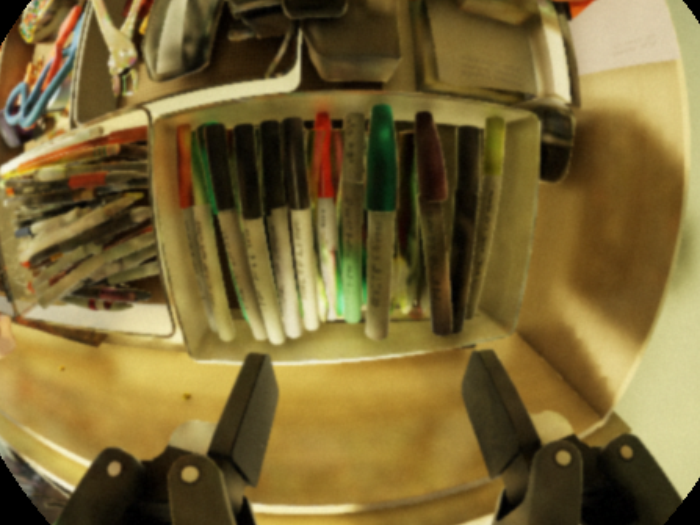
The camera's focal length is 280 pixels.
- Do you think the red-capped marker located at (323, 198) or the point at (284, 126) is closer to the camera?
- the point at (284, 126)
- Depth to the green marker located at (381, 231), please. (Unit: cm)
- about 14.9cm
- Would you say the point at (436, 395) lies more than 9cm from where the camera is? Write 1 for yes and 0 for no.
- 1
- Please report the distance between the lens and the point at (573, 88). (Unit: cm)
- about 12.1cm
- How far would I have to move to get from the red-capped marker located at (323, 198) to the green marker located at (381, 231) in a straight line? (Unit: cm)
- about 4.2cm
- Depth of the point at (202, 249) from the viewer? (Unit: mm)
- about 155mm
